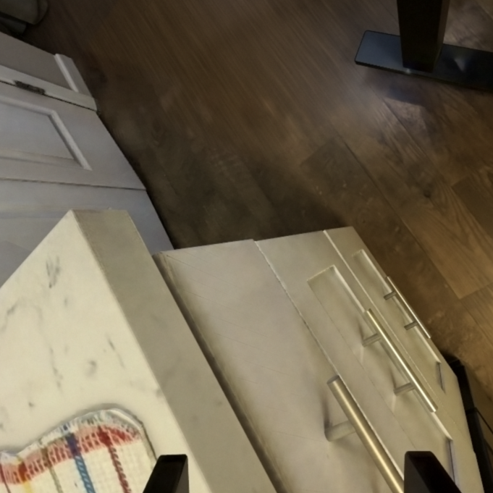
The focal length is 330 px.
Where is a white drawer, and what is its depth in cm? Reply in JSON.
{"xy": [425, 362], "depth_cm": 69.3}
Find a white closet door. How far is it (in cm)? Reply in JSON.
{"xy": [54, 125], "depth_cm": 117.2}
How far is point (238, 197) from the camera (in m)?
1.181
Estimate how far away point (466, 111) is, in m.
0.871
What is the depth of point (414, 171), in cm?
93.2
